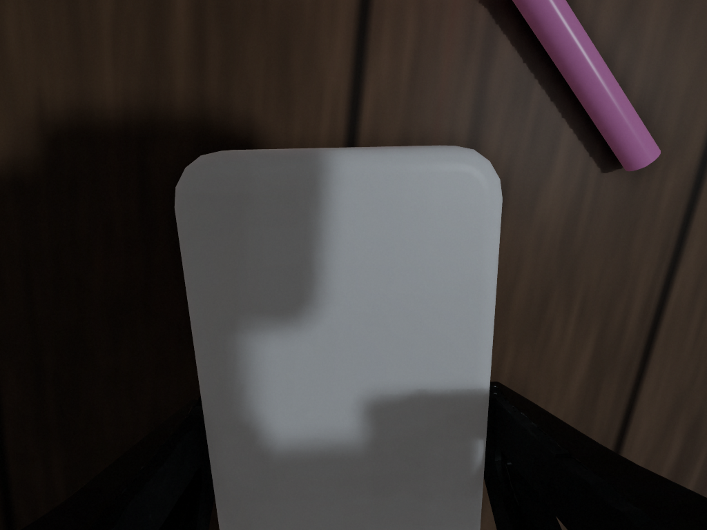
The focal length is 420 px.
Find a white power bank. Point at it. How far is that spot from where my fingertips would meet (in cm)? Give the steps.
Where the fingertips would meet: pixel (348, 412), depth: about 9.4 cm
White power bank: pixel (359, 332), depth: about 7.9 cm
Forward = object depth - fingertip depth = 7.9 - 9.4 = -1.5 cm
Right of the fingertips: about 0.2 cm
Down from the fingertips: about -2.1 cm
Total distance = sqrt(forward^2 + right^2 + down^2) = sqrt((-1.5)^2 + 0.2^2 + (-2.1)^2) = 2.6 cm
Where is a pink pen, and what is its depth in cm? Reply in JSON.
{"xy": [600, 85], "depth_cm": 9.3}
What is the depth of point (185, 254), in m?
0.073
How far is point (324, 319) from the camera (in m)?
0.078
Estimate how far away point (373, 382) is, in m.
0.082
